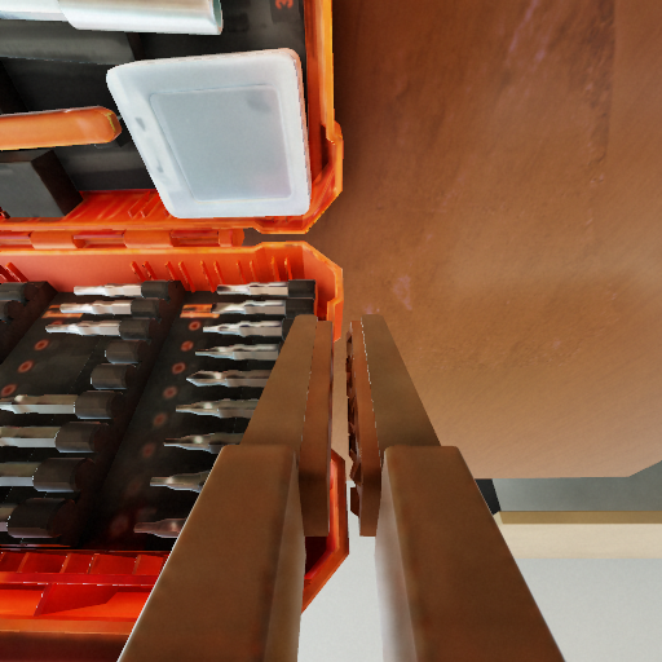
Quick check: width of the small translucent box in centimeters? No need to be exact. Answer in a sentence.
My estimate is 4 cm.
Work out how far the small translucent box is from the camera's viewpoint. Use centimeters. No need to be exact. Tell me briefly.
About 8 cm.
